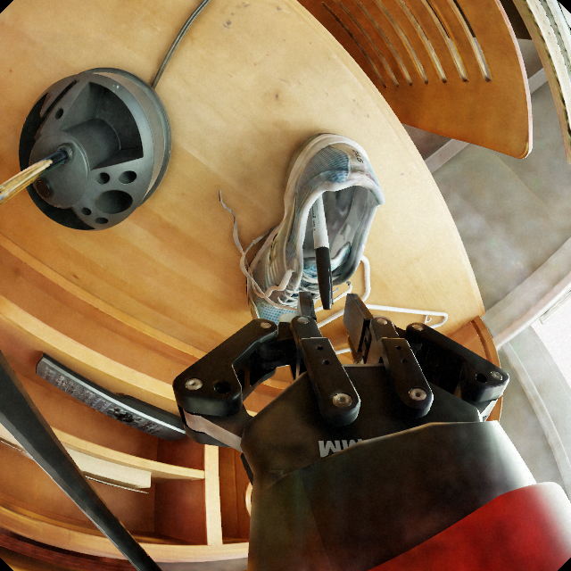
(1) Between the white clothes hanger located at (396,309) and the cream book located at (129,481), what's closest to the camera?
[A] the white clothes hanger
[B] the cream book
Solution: B
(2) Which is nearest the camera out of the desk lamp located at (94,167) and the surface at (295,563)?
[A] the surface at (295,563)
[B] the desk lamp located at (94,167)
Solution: A
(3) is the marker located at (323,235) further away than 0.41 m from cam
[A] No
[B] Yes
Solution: A
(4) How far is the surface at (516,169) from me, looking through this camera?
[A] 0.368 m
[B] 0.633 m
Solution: B
